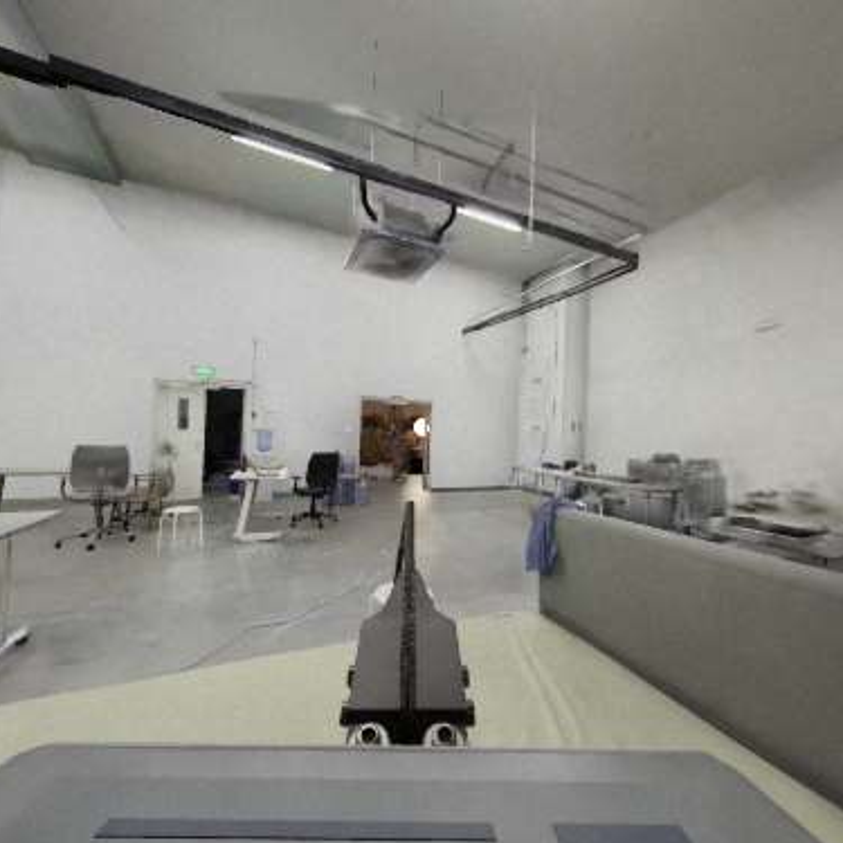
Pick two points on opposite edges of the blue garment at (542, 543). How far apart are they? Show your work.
Actual size ≈ 36.3 cm
Opposite edges: (530, 570), (564, 498)
Size in pixels = sqrt((564 - 530)^2 + (570 - 498)^2) = 80 px
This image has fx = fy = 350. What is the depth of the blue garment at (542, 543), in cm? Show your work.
Depth = focal length * actual size / size in pixels = 350 * 36.3 / 80 = 158.8 cm
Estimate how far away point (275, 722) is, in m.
0.978
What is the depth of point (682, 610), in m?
1.093
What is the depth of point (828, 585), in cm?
82.4
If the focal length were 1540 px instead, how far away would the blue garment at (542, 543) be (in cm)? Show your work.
Depth = focal length * actual size / size in pixels = 1540 * 36.3 / 80 = 698.8 cm
